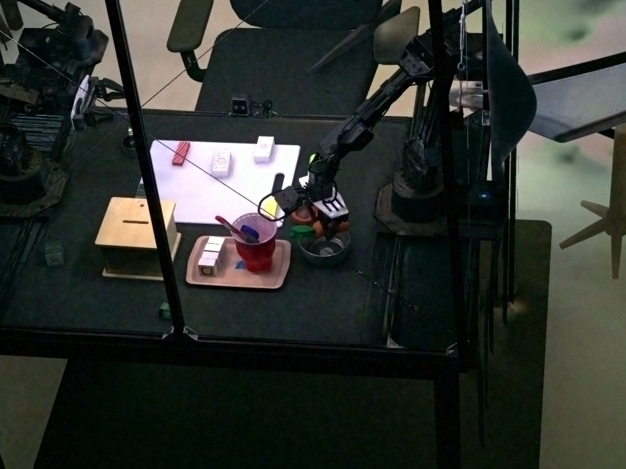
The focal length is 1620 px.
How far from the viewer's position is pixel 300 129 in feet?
12.853

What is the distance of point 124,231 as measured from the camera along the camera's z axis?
3557mm

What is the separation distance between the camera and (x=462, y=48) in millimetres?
2928

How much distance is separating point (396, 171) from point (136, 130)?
31.63 inches

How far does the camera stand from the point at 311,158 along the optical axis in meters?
3.809

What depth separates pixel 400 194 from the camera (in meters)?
3.587

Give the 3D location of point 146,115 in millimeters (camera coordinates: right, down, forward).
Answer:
(-411, -296, 4002)

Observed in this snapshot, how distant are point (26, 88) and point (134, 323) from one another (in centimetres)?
58.5

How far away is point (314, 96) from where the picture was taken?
4255 mm

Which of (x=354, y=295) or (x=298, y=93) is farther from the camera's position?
(x=298, y=93)

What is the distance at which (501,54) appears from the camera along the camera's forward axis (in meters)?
3.480

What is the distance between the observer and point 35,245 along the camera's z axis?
3.707 m

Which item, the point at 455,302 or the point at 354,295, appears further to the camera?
the point at 354,295

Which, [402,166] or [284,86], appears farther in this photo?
[284,86]

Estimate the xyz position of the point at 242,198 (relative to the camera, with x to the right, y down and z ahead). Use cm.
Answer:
(-16.4, -8.3, 375.2)

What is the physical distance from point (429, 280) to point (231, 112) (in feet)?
2.479

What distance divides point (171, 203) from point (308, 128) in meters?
0.474

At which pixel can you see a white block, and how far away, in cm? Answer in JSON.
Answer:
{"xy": [261, 146], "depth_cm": 383.9}
